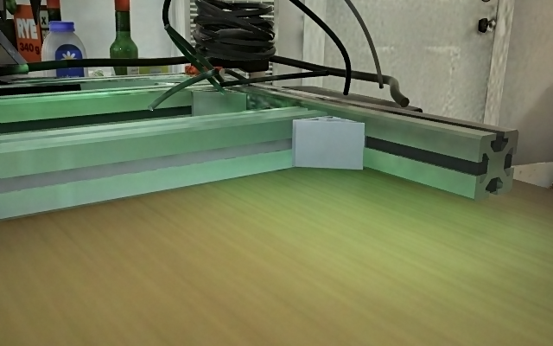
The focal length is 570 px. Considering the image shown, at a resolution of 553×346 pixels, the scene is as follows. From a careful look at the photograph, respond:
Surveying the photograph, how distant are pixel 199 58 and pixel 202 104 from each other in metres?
0.06

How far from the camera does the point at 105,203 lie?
0.34 m

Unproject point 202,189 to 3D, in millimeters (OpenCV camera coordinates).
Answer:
(-48, 11, 371)

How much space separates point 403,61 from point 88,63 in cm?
218.0

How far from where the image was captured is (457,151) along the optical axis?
34.1cm

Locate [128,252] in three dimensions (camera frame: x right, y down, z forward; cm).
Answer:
(-7.2, 3.8, 27.7)

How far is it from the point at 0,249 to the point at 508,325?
232 millimetres

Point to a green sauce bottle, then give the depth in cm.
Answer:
[123, 51], 96.3 cm

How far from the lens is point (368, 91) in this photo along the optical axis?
2540 millimetres

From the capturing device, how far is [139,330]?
21.1 centimetres

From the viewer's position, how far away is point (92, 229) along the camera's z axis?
0.993 ft

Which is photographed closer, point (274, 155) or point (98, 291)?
point (98, 291)

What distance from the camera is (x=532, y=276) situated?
262 mm

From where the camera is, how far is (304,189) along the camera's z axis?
14.78 inches

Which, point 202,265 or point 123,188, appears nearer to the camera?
point 202,265

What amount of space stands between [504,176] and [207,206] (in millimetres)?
183

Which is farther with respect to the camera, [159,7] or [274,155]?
[159,7]

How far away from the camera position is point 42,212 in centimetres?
31.8
